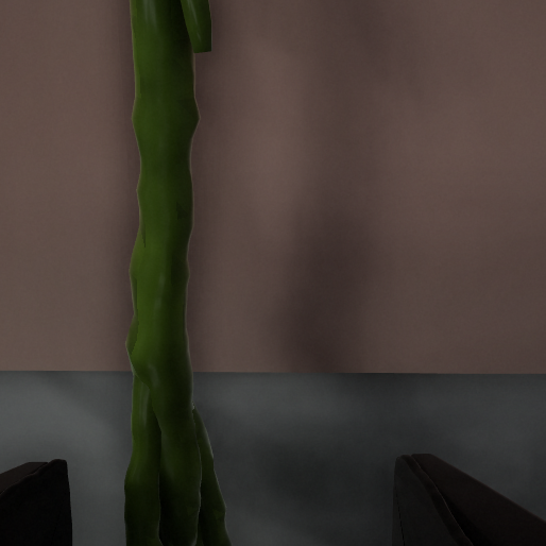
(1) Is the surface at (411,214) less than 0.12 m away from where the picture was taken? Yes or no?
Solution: yes
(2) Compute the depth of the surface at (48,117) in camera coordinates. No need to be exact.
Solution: 0.07 m
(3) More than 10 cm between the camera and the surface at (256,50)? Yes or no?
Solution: no
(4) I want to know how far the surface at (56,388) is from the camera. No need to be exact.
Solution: 0.10 m
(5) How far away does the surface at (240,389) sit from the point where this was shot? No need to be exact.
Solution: 0.10 m
